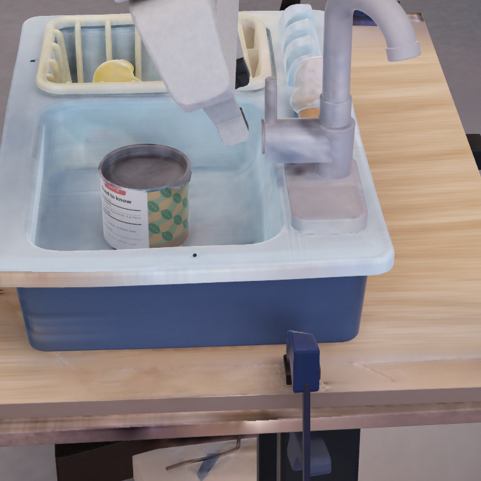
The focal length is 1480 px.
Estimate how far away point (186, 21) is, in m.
0.882
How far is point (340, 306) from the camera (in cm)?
100.4
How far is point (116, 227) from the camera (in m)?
1.062
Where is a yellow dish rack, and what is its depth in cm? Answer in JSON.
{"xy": [48, 81], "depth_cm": 116.0}
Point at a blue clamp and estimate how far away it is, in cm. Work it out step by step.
Pixel: (300, 362)
Endpoints: (296, 331), (311, 476)
Apparent size = sqrt((311 - 296)^2 + (476 - 331)^2) = 146 px
Real size: about 10.0 cm
Distance = focal length * real size / apparent size = 1480 * 10.0 / 146 = 101.4 cm
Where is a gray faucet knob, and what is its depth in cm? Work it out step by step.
Pixel: (270, 112)
Endpoints: (270, 76), (270, 124)
Apparent size = 124 - 76 = 48 px
Real size: about 3.3 cm
Distance = focal length * real size / apparent size = 1480 * 3.3 / 48 = 101.8 cm
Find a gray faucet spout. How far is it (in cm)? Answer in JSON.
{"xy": [332, 79], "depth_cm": 98.9}
